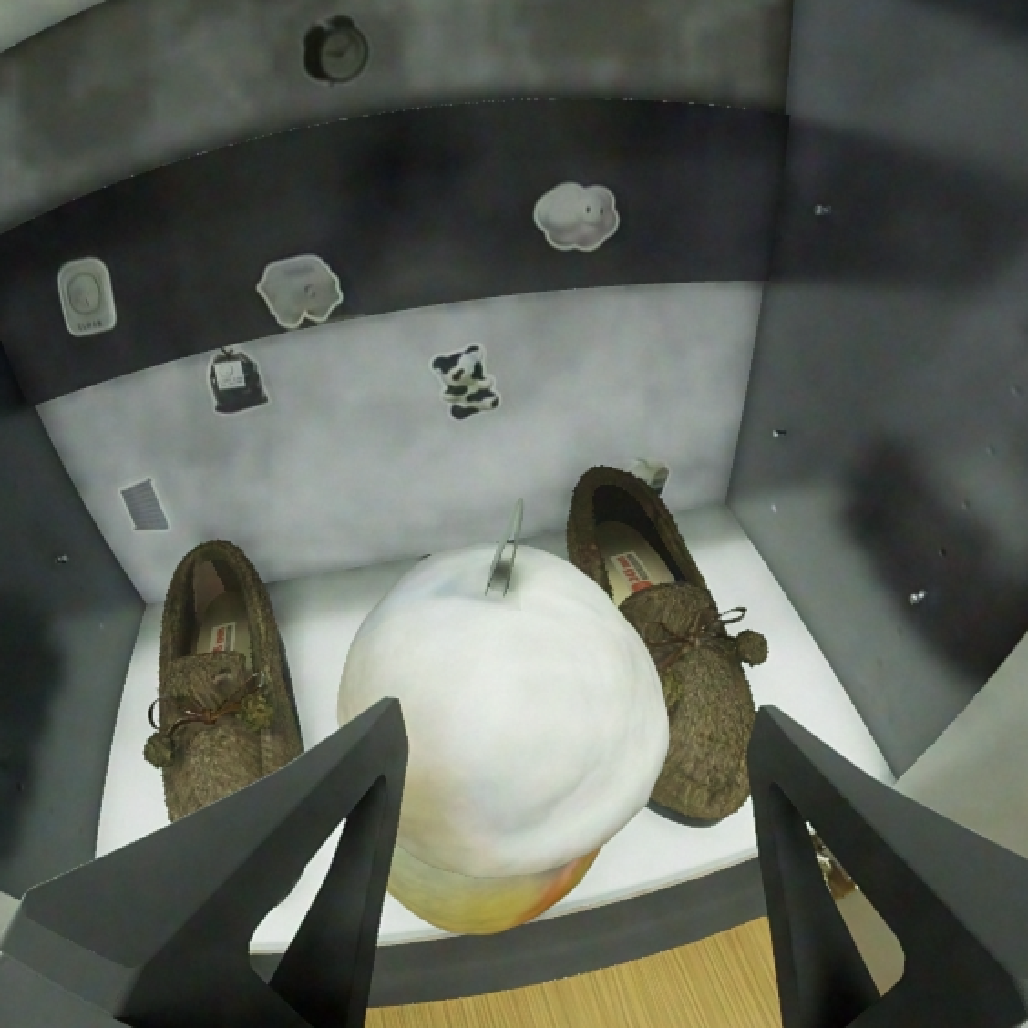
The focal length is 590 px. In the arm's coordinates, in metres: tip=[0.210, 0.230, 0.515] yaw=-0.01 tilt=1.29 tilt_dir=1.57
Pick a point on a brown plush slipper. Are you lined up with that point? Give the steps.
Brown plush slipper: pixel (250, 731)
Going straight down, the gripper lands at: (578, 967)
Gap right in the picture ≈ -0.174 m
Gap up in the picture ≈ 0.071 m
Picture right, in the arm's axes = (cos(yaw), sin(yaw)) = (cos(-0.01), sin(-0.01)) = (1.000, -0.010)
Picture up, in the arm's axes = (-sin(yaw), cos(yaw)) = (0.010, 1.000)
Move = gap right * picture right + gap up * picture up = -0.174 * (1.000, -0.010) + 0.071 * (0.010, 1.000) = (-0.173, 0.073) m
New position = tip + move = (0.210, 0.230) + (-0.173, 0.073) = (0.037, 0.303) m
Distance to move = sqrt((-0.173)^2 + 0.073^2) = 0.188 m
Lined up (within 0.02 m)? 0.188 >= 0.02, so no
